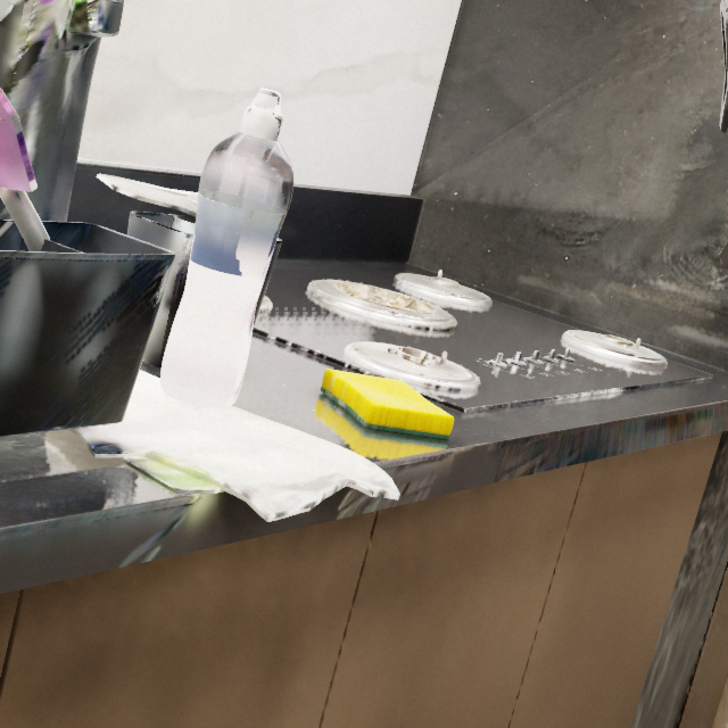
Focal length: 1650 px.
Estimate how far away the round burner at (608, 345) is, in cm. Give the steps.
Physical span ≈ 13.3 cm
Opposite edges: (562, 336), (664, 357)
Span in the image = √((664 − 562)² + (357 − 336)²) = 104 px
Distance = focal length × physical span ÷ span in the image = 1650 × 13.3 ÷ 104 = 211.0 cm
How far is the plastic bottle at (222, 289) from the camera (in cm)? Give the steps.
Physical span ≈ 20.4 cm
Opposite edges: (196, 405), (257, 137)
Span in the image = √((257 − 196)² + (405 − 137)²) = 275 px
Distance = focal length × physical span ÷ span in the image = 1650 × 20.4 ÷ 275 = 122.4 cm
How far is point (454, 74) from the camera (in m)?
2.348
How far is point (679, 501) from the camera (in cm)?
209.9
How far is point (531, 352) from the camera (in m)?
1.884
